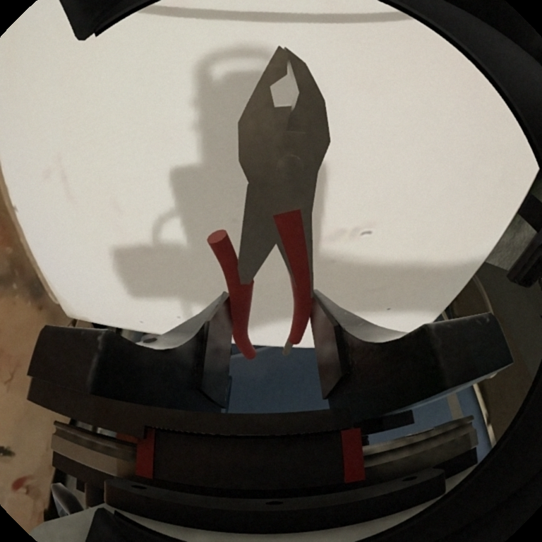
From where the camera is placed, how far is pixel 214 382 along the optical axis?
9.5 centimetres

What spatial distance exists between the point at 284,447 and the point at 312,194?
0.085m

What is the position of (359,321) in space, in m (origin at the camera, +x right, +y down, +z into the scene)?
(0.034, 0.019, 0.089)

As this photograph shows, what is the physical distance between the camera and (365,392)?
0.064 metres

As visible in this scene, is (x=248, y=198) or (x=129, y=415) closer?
(x=129, y=415)

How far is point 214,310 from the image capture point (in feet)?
0.361

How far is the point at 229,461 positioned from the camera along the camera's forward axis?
0.082 ft

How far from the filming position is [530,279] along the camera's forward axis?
0.737ft

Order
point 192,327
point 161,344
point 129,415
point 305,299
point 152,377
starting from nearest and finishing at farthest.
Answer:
point 129,415 → point 152,377 → point 161,344 → point 192,327 → point 305,299

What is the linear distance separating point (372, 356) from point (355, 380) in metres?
0.020

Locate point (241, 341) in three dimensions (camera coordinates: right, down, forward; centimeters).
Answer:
(-2.0, 4.7, 16.0)

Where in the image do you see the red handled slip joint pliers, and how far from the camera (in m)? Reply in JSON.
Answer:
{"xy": [287, 151], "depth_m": 0.079}

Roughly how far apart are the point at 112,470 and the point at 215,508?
0.81 inches

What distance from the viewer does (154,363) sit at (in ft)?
0.170

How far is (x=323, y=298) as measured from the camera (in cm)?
12.4

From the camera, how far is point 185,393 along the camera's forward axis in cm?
6.9

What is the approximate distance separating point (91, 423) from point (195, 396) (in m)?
0.056

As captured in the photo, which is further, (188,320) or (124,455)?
(188,320)
